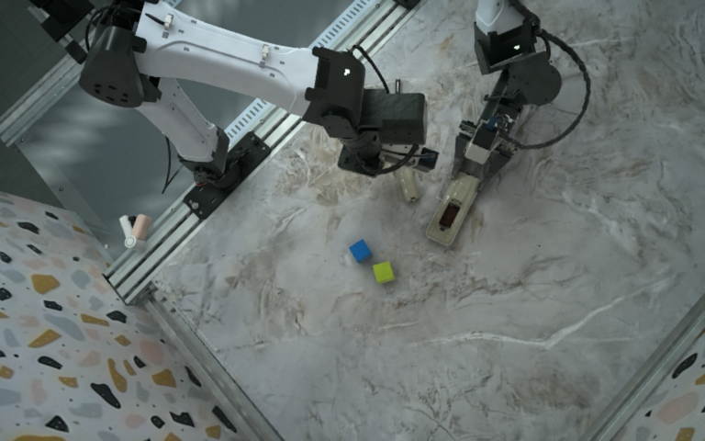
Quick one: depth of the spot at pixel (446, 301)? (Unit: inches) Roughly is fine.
27
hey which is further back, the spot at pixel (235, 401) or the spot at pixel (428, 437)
spot at pixel (235, 401)
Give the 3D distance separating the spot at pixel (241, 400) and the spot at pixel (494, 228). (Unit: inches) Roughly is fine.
21
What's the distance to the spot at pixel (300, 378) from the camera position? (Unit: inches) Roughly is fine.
28
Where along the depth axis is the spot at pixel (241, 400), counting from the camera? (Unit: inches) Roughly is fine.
28
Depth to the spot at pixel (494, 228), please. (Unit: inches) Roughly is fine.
28
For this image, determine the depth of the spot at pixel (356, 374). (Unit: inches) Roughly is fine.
27
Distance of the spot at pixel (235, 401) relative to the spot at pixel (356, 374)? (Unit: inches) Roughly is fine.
10
